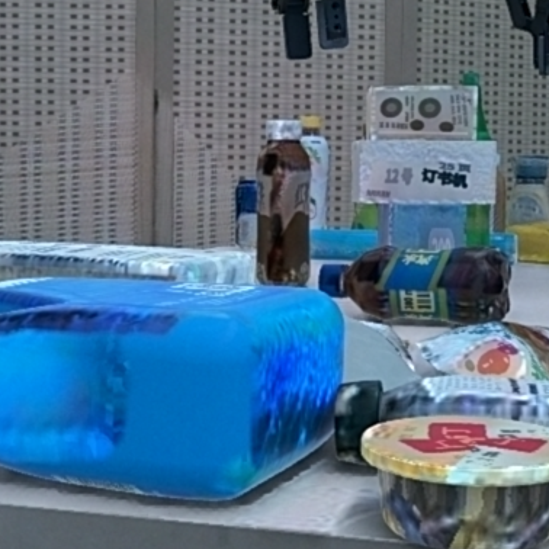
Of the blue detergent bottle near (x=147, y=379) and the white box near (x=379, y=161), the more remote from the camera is the white box.
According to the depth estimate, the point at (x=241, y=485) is 40 centimeters from the camera.
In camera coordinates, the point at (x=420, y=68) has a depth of 205 centimeters.
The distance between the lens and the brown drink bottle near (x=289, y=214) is 116 centimeters.
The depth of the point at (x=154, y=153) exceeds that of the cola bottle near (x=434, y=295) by 104 centimeters.
